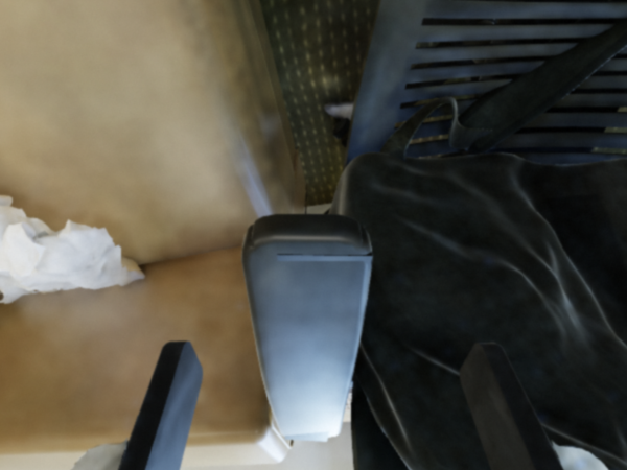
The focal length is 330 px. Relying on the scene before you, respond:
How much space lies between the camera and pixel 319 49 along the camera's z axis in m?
0.663

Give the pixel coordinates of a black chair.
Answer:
(309, 336)

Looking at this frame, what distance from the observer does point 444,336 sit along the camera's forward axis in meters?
0.207

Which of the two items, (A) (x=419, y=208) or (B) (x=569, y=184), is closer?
(A) (x=419, y=208)

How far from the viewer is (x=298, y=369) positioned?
0.572 feet

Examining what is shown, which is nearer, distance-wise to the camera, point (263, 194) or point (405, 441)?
point (405, 441)

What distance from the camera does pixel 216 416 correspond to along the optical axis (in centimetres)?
34.5

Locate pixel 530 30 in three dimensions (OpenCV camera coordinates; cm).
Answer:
(17.6, -16.6, 27.0)

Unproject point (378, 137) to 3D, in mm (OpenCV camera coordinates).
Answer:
(66, -99, 336)

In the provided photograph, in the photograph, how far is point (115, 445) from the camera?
78 millimetres

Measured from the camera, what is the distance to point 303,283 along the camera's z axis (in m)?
0.133

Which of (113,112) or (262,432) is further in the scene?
(113,112)

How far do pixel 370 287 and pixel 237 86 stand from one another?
0.278 meters

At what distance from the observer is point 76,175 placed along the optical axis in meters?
0.411

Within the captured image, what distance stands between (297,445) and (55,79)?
595 mm

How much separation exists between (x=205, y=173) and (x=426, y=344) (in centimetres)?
33.4

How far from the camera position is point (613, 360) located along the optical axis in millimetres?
216

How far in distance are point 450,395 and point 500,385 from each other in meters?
0.096
